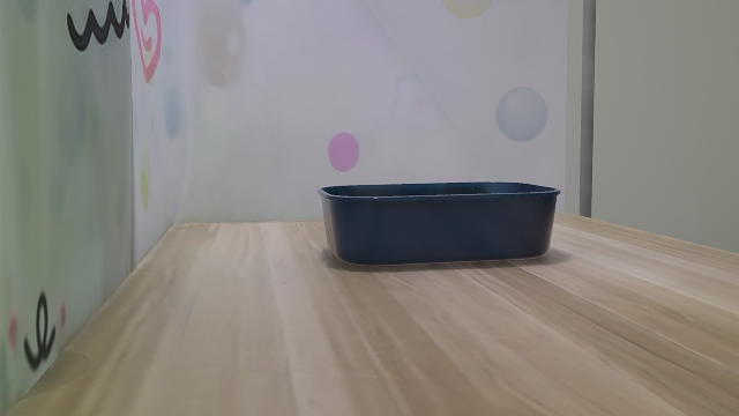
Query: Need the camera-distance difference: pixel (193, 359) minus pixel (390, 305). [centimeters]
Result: -11.8 centimetres
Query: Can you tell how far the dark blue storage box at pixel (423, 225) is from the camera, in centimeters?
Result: 64.6 centimetres
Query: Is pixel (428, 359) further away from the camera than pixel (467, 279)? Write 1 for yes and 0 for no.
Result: 0
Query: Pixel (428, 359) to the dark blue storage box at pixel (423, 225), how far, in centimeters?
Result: 27.1 centimetres
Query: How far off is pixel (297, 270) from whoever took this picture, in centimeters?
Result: 64.0 centimetres
